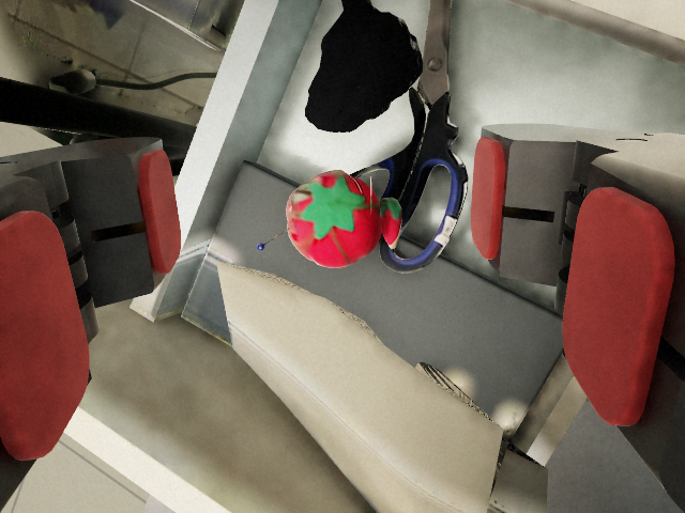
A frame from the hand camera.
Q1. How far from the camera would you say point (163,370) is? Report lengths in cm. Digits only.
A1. 24.5

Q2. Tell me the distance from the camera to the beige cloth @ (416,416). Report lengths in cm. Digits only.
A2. 19.4

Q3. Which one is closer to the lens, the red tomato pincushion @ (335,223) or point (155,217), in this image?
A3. point (155,217)

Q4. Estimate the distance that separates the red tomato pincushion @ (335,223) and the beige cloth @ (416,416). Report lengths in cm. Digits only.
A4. 9.2

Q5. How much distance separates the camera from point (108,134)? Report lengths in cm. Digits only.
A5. 36.0

